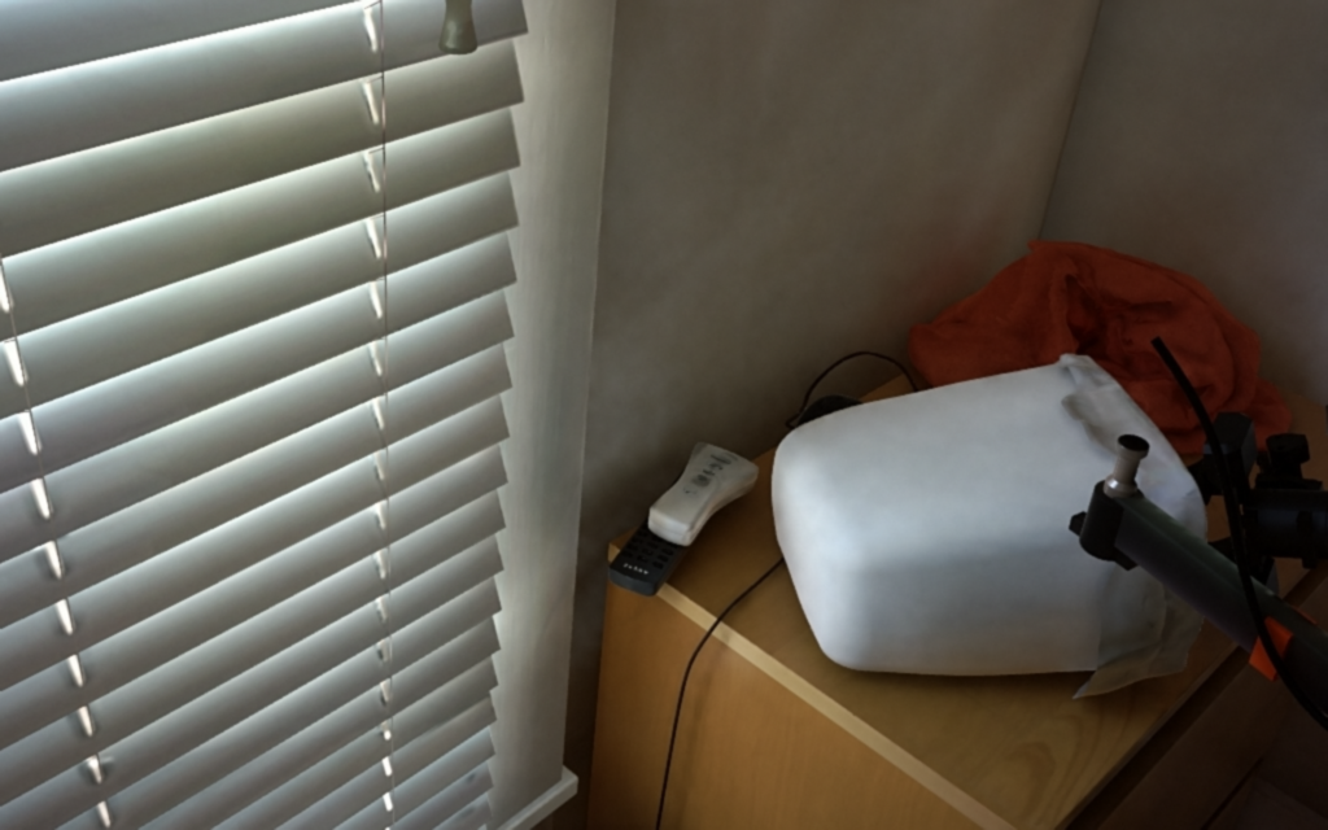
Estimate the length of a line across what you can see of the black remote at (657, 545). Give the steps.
Physical size ≈ 4.9 cm
Endpoints: (635, 530), (679, 561)
Size in pixels = √((679 - 635)² + (561 - 530)²) = 54 px
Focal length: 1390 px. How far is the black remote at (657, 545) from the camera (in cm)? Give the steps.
Distance = focal length × physical size / size in pixels = 1390 × 4.9 / 54 = 126.1 cm
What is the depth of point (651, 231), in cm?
119.8
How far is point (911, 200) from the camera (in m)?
1.539
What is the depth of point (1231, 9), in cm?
158.8
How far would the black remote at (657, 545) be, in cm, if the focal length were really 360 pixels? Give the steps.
Distance = focal length × physical size / size in pixels = 360 × 4.9 / 54 = 32.7 cm
